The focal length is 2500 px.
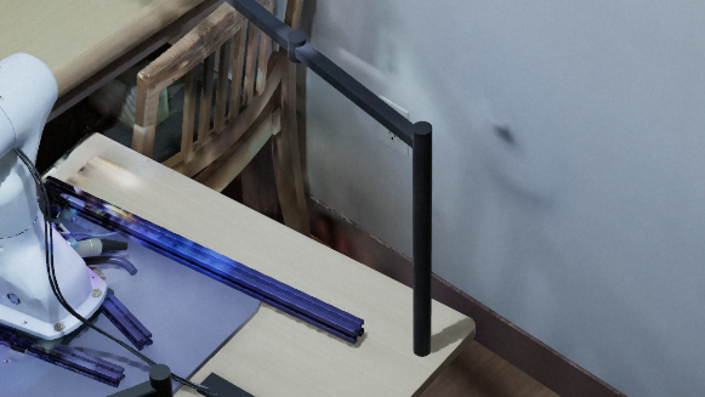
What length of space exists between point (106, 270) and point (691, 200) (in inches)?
38.74

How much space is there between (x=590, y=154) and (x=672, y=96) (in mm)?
277

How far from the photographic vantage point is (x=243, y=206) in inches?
158.58

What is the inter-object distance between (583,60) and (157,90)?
0.709m

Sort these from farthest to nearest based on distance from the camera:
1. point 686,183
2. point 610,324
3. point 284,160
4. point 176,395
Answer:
point 284,160
point 610,324
point 686,183
point 176,395

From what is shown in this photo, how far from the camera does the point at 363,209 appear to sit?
487.5cm

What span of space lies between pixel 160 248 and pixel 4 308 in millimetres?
276

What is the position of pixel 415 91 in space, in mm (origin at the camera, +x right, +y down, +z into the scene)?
(114, -194, 4531)

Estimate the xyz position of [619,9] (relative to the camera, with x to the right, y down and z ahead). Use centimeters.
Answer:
(42.8, -30.4, 401.0)

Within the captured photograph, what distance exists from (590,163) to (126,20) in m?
0.843

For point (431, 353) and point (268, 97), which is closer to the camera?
point (431, 353)

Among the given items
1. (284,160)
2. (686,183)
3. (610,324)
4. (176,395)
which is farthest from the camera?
(284,160)

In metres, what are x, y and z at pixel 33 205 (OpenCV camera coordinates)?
(-0.478, 0.011, 3.744)

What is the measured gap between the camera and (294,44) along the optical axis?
3.623 m

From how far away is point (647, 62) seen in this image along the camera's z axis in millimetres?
4035

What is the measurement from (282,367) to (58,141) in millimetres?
979

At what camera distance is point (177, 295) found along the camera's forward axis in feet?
12.723

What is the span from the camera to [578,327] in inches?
180.62

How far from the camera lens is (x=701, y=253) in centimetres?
421.2

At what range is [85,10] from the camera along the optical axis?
14.365 ft

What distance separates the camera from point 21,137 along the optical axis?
3640 mm

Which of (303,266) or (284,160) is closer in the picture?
(303,266)

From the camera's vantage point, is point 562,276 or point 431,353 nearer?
point 431,353
